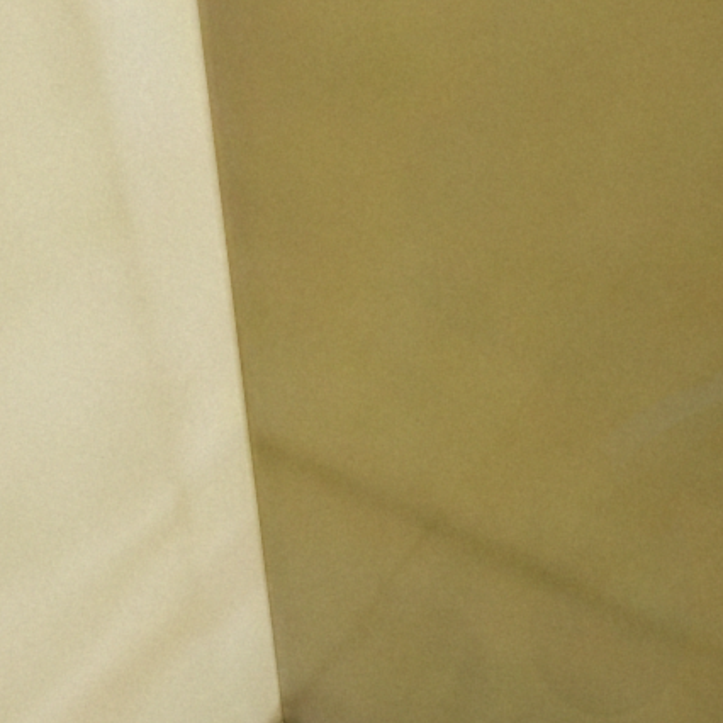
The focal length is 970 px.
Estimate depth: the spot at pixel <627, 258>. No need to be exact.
Estimated at 24 cm.

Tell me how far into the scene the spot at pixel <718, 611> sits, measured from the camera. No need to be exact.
About 29 cm.

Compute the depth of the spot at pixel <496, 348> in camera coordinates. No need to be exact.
Estimated at 28 cm.

